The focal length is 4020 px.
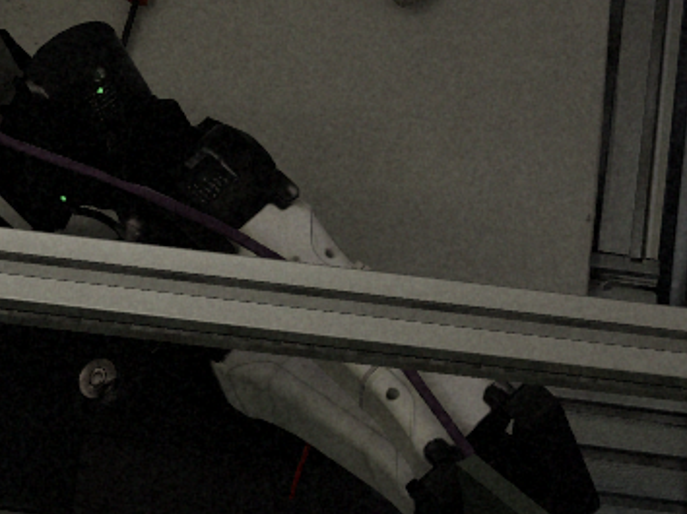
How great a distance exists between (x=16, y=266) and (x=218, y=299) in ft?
0.263

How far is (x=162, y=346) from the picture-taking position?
8.079 ft

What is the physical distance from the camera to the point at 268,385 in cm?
240.7

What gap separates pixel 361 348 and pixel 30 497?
1.011 m

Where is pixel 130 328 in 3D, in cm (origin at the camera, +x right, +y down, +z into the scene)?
(-8.3, 2.8, 157.6)

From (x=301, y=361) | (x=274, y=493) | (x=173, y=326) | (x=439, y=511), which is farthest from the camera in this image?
(x=274, y=493)

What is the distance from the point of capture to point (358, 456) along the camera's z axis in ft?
7.752

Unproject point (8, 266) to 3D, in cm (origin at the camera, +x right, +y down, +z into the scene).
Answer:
(-13.1, 0.4, 156.9)

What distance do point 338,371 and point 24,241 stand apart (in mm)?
726

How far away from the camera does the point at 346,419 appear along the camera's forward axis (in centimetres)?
236.5

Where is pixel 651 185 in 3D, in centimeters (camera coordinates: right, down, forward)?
(20.5, -4.8, 268.9)

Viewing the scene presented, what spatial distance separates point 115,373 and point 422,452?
385 millimetres

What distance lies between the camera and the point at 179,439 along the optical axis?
8.415 feet

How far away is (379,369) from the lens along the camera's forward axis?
7.393ft

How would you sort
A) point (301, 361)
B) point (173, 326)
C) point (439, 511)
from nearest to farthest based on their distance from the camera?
point (173, 326) → point (439, 511) → point (301, 361)

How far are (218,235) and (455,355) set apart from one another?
721 mm

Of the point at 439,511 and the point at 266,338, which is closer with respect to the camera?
the point at 266,338

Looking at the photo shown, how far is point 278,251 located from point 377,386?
0.323 feet

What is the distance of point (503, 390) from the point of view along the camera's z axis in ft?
7.367

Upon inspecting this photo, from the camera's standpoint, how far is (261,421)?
2538 millimetres

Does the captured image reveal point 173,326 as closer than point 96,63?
Yes

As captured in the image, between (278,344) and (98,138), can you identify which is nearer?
(278,344)

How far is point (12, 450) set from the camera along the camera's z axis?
2.564 m
